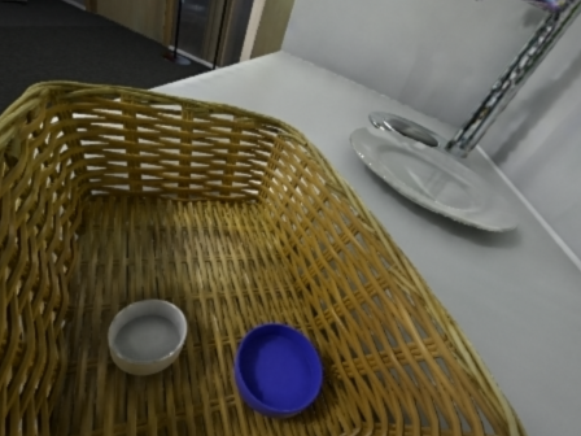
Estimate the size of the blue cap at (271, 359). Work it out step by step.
Real span ≈ 4.0 cm
Opposite edges: (255, 327), (298, 412)
Span in the image = sqrt((298 - 255)^2 + (412 - 327)^2) = 95 px
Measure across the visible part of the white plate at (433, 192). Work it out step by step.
Real span ≈ 22.5 cm
Opposite edges: (350, 138), (517, 222)
Span in the image = sqrt((517 - 350)^2 + (222 - 138)^2) = 187 px
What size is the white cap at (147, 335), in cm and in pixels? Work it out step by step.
Real span ≈ 3.1 cm
Opposite edges: (147, 299), (147, 374)
Span in the image = 374 - 299 = 75 px
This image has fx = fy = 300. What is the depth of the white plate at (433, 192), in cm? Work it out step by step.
Distance = focal length * real span / span in the image = 300 * 22.5 / 187 = 36.1 cm
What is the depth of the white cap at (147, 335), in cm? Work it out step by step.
Distance = focal length * real span / span in the image = 300 * 3.1 / 75 = 12.4 cm
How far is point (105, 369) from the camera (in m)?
0.120
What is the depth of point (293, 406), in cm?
13.0
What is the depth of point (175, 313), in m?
0.137
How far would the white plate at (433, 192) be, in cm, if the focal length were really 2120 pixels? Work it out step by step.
Distance = focal length * real span / span in the image = 2120 * 22.5 / 187 = 255.1 cm
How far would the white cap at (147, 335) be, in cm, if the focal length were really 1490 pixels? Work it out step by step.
Distance = focal length * real span / span in the image = 1490 * 3.1 / 75 = 61.6 cm
